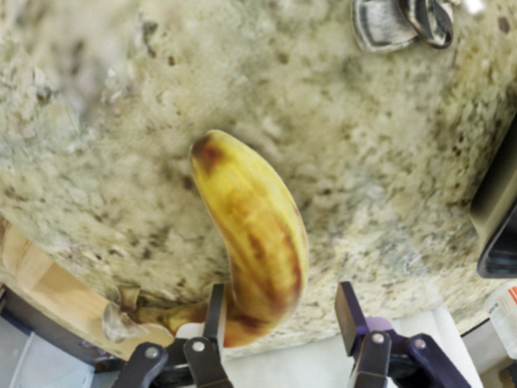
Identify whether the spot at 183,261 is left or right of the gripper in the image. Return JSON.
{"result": "left"}

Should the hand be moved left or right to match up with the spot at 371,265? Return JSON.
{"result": "right"}

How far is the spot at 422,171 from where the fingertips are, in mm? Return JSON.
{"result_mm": 101}

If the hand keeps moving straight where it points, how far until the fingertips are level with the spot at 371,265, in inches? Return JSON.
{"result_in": 1}

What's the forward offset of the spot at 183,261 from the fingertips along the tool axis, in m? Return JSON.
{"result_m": 0.02}

